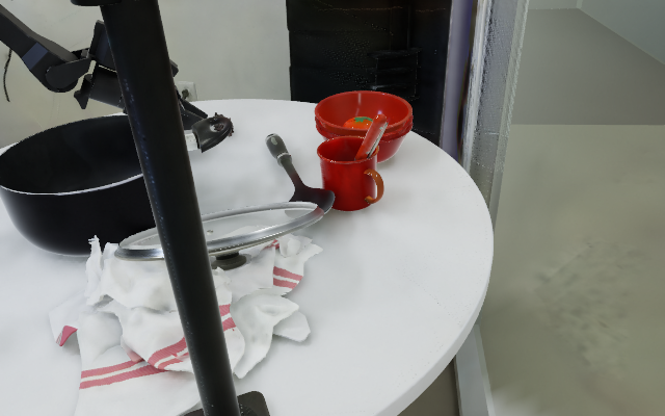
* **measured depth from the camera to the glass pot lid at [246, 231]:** 27.3 inches
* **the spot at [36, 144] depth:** 30.4 inches
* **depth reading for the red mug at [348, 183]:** 28.7 inches
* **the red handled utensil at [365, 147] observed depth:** 27.4 inches
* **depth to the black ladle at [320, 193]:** 30.1 inches
